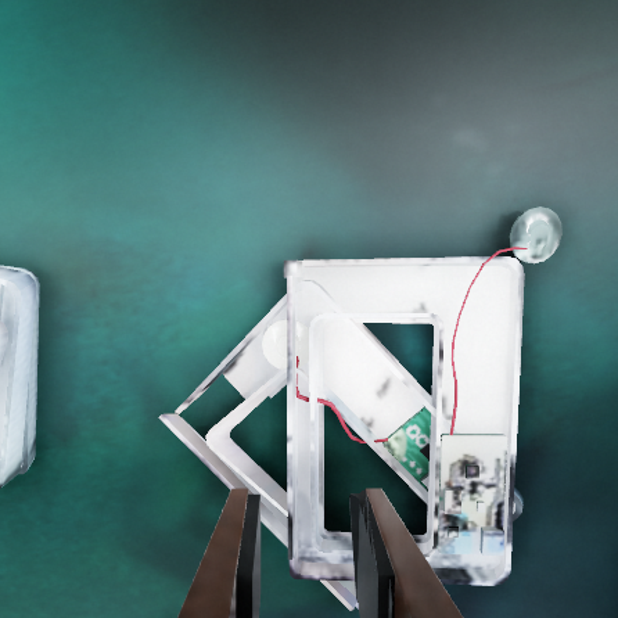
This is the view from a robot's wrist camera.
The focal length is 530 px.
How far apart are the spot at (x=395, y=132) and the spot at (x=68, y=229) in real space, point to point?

Approximately 4 inches

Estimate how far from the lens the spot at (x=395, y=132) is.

Approximately 6 inches

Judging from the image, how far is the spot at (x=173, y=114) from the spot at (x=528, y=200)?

Approximately 4 inches

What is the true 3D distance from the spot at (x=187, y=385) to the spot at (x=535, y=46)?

Approximately 5 inches

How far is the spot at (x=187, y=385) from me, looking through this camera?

Approximately 6 inches

